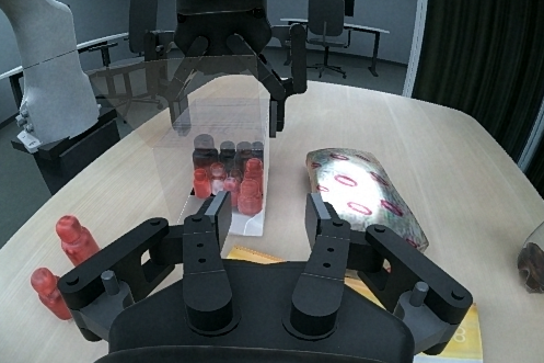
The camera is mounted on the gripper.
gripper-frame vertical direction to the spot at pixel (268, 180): Down.
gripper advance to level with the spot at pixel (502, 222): 63 millimetres.
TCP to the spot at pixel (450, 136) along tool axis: 280 millimetres.
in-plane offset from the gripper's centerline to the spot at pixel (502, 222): Right 287 millimetres; down 53 millimetres.
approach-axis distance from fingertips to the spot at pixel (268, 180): 130 millimetres.
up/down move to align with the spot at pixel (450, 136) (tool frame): Up 19 millimetres.
